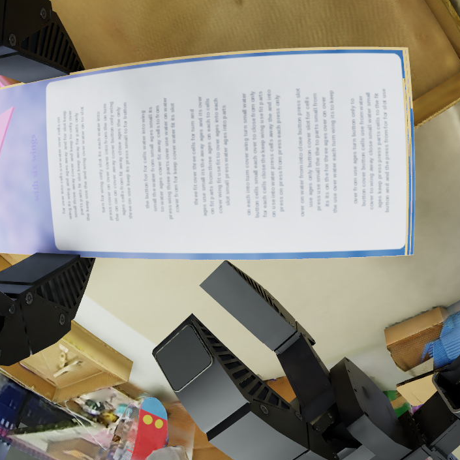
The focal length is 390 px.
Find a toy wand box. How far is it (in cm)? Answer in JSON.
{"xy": [27, 164], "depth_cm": 16.9}
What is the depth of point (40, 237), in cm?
17.2
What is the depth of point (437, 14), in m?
0.303
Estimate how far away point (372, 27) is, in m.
0.332
